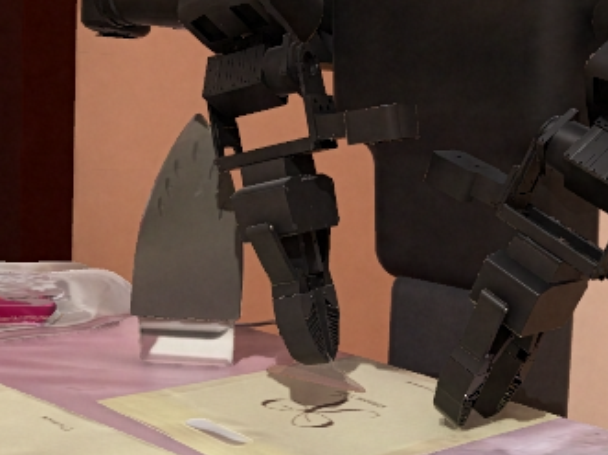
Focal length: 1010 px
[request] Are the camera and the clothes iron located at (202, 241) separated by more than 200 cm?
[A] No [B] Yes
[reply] A
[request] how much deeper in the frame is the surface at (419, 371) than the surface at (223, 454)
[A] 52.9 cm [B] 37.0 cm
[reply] B
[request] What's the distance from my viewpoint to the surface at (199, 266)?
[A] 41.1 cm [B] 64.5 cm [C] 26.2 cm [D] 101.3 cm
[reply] D
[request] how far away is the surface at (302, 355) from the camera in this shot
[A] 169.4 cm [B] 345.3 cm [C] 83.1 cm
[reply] C
